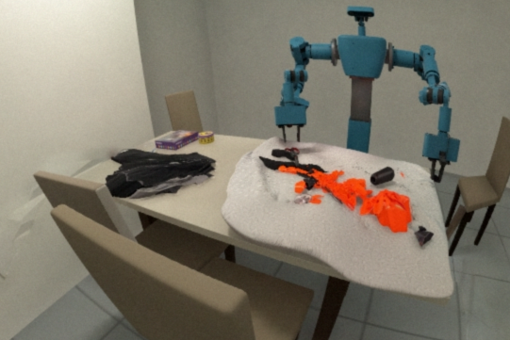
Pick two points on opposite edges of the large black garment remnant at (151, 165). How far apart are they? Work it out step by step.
Real span: about 48.8 cm
Opposite edges: (105, 179), (197, 152)
Span in pixels = sqrt((197 - 105)^2 + (179 - 152)^2) = 96 px
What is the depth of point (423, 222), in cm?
69.7
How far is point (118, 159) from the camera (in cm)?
143.2
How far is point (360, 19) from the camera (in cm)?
114.6
